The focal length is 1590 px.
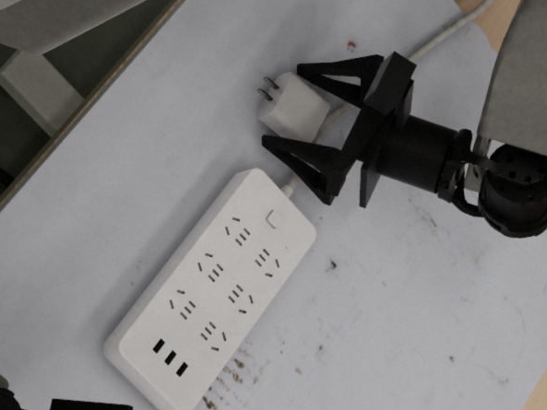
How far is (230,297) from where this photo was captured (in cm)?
132.0

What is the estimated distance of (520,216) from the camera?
1332 mm

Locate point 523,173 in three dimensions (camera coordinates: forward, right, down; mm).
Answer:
(1310, 206, -26)

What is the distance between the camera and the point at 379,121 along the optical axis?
134.6cm

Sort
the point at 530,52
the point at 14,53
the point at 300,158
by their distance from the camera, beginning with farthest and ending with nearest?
the point at 14,53
the point at 300,158
the point at 530,52

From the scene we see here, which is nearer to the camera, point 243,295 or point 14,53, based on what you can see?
point 243,295

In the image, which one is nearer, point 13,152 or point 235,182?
point 235,182

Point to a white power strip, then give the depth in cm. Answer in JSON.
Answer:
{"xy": [168, 333], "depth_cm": 128.0}

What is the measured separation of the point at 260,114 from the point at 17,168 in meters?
0.690

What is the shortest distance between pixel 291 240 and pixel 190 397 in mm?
170

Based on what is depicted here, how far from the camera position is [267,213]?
1.353 meters

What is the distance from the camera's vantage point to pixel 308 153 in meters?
1.340

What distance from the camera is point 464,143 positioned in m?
1.325

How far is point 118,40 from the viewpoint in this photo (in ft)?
6.944

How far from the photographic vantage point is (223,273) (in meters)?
1.318

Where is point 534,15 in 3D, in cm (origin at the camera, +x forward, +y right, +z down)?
(126.3, 20.7, -15.1)

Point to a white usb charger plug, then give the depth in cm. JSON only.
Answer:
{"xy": [286, 100], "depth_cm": 138.2}

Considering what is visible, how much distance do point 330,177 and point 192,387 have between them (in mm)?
211

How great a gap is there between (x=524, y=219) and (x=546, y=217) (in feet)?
0.077
